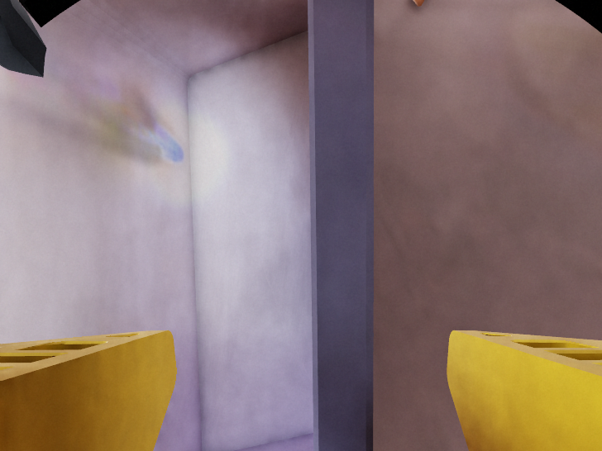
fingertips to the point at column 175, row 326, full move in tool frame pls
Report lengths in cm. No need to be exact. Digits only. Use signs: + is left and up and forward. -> (+11, -9, +18)
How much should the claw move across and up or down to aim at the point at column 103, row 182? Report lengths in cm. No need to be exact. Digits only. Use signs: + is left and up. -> (+12, +3)
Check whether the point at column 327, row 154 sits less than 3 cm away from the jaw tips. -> No.
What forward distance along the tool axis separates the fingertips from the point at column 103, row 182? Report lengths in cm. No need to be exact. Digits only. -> 14
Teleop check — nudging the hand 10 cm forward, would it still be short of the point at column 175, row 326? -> Yes.
